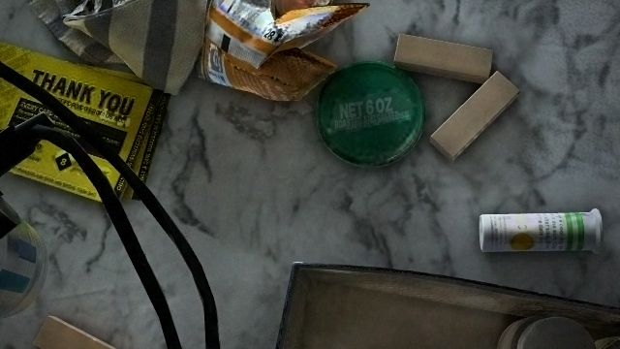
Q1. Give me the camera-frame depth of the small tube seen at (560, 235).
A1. Roughly 0.615 m.

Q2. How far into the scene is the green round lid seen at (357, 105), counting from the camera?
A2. Its depth is about 0.672 m.

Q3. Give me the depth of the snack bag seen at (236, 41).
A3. 0.623 m, roughly.

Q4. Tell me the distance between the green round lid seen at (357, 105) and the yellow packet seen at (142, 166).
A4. Estimated: 0.180 m.

